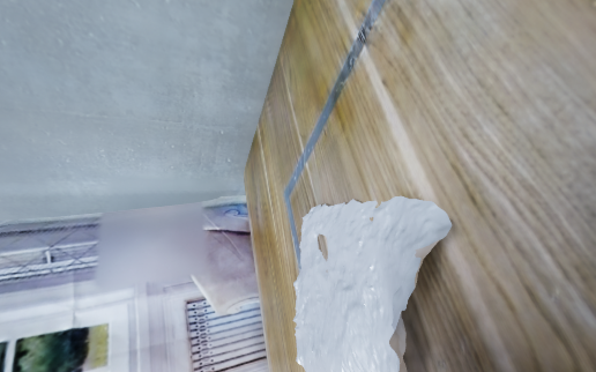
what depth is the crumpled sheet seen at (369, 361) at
~28.1 centimetres
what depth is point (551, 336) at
~14.7 centimetres
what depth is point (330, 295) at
~36.0 centimetres
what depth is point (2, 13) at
~47.8 centimetres
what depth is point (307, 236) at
~42.3 centimetres
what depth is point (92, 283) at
~65.6 centimetres
